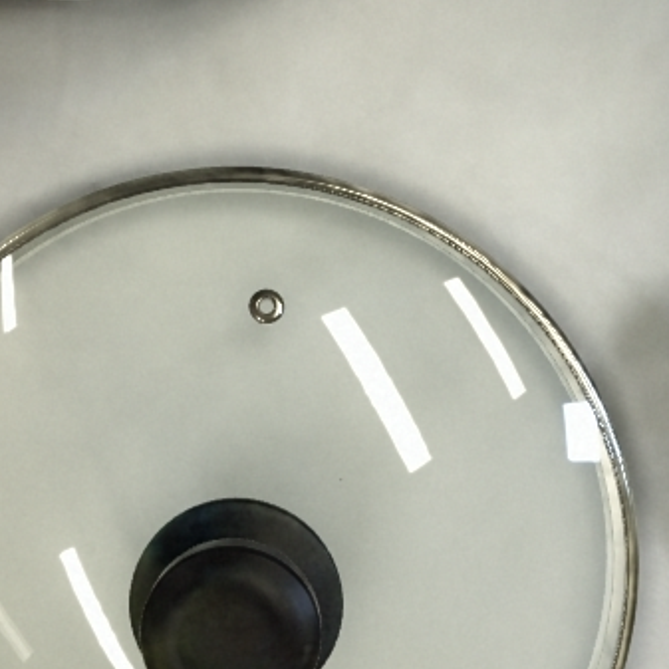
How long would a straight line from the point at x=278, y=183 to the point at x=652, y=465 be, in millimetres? 150 mm.
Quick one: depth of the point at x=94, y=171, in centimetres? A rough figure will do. 22 cm.
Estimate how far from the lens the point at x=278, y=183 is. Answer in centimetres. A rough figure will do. 21 cm.
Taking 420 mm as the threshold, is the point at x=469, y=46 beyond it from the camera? No.
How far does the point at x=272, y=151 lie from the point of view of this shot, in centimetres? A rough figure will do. 23 cm.
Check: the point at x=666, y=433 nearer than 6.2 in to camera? No.
